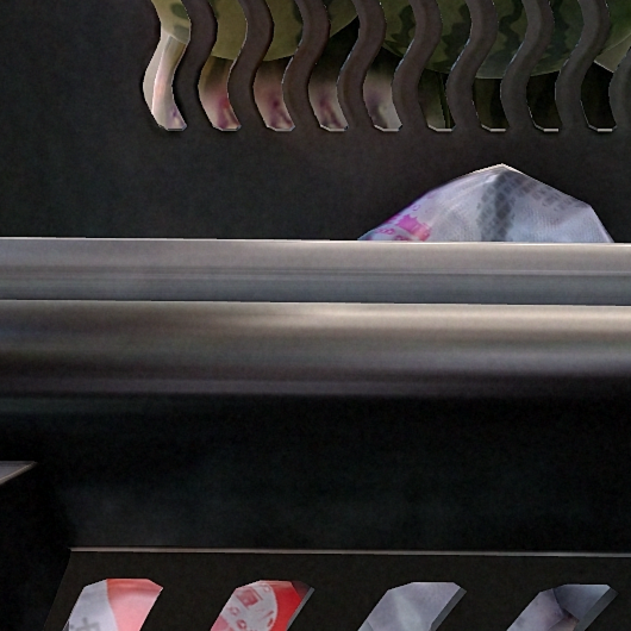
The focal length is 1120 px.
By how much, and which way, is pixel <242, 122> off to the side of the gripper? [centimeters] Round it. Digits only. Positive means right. -9
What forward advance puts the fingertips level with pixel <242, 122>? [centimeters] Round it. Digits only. 35
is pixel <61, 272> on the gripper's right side nope
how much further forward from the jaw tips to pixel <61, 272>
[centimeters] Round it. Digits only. 1
